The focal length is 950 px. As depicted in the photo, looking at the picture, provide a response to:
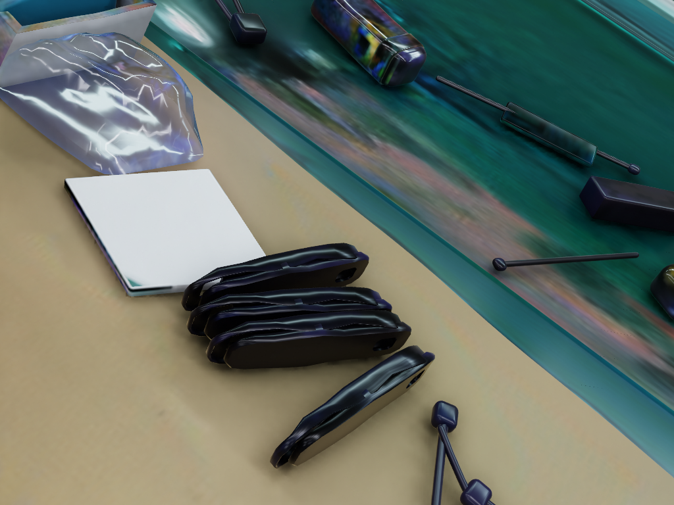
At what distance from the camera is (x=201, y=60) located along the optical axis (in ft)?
2.037

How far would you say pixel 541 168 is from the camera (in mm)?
687

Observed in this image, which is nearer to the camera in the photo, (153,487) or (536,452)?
(153,487)

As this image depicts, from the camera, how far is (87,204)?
489mm

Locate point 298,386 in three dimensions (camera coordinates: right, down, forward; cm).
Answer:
(-1.9, 6.5, 46.6)

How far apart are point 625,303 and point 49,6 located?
1.295ft

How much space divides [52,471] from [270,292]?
0.426 ft

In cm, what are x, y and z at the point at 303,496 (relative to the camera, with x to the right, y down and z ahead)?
(-1.5, 10.9, 42.6)

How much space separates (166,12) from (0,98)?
0.165 meters

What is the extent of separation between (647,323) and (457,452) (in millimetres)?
203

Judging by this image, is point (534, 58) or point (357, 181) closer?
point (357, 181)

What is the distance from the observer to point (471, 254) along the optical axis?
59.6cm

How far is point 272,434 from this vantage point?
442 mm

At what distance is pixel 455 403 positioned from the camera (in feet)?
1.621

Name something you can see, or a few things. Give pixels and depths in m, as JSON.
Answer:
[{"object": "clear bag", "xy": [110, 97], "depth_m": 0.506}, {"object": "small white box", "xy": [179, 231], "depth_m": 0.498}]

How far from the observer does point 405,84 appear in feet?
2.291

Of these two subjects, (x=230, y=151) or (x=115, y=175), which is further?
(x=230, y=151)

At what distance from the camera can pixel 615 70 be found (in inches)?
32.59
